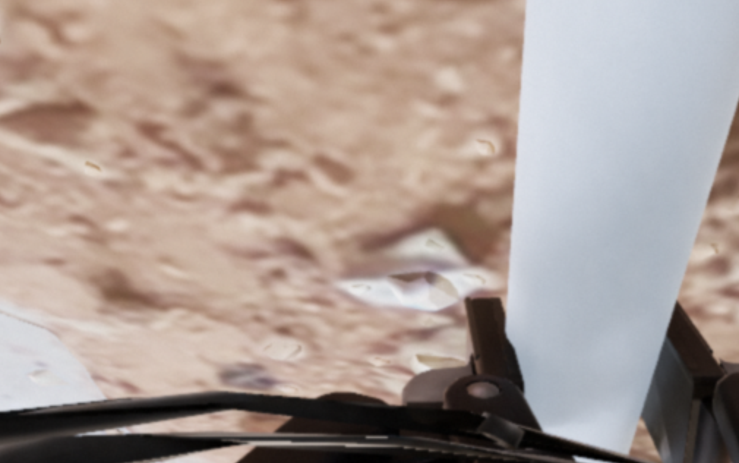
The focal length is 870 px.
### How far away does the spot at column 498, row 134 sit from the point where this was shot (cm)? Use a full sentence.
The spot at column 498, row 134 sits 34.2 cm from the camera.

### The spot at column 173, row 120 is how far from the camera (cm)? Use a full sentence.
The depth of the spot at column 173, row 120 is 35.9 cm.

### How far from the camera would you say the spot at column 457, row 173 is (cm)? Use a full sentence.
From the viewpoint of this photo, the spot at column 457, row 173 is 35.9 cm away.

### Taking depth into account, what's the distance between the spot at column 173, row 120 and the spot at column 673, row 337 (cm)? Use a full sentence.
The distance of the spot at column 173, row 120 from the spot at column 673, row 337 is about 25.8 cm.

